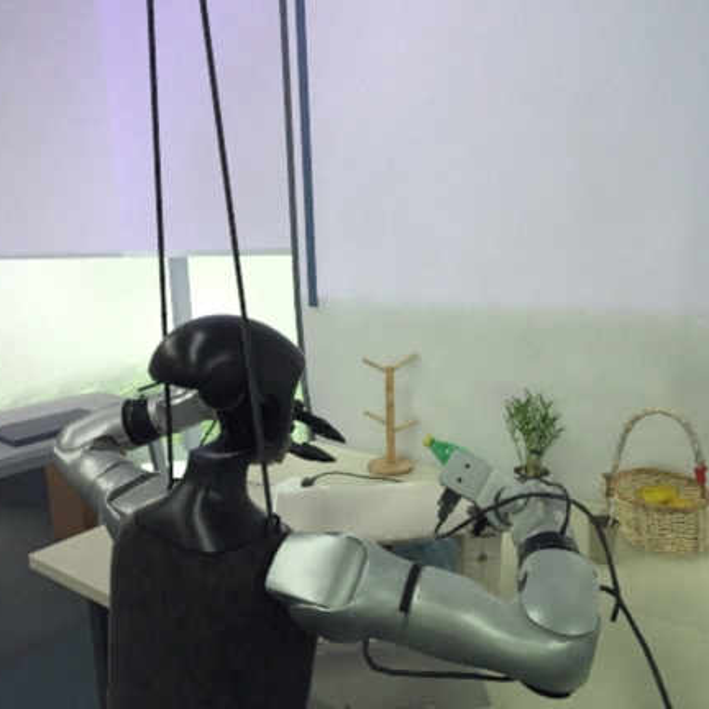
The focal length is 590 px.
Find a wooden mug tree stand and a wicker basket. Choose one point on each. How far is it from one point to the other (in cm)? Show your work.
Wooden mug tree stand: pixel (406, 466), depth ≈ 147.9 cm
Wicker basket: pixel (635, 521), depth ≈ 105.7 cm
Gap across the image ≈ 40.2 cm
Depth gap = 147.9 − 105.7 = 42.2 cm
Distance = √(gap across the image² + depth gap²) = √(40.2² + 42.2²) = 58.3 cm
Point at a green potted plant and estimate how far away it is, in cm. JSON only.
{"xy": [522, 470], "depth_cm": 128.3}
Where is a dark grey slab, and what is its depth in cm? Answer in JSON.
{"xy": [10, 434], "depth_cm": 189.3}
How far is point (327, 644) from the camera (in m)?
0.779
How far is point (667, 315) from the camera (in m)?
1.143
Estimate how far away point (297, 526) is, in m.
0.802
